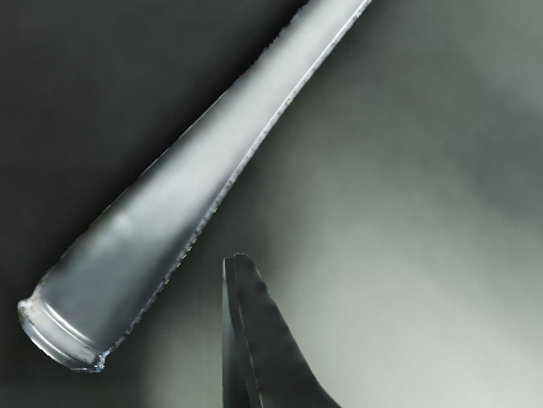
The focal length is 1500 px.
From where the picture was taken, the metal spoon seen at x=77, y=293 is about 18.8 cm away.
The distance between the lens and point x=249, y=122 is 18.4 cm.
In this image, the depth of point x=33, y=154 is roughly 18.8 cm.
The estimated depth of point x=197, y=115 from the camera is 18.9 cm.
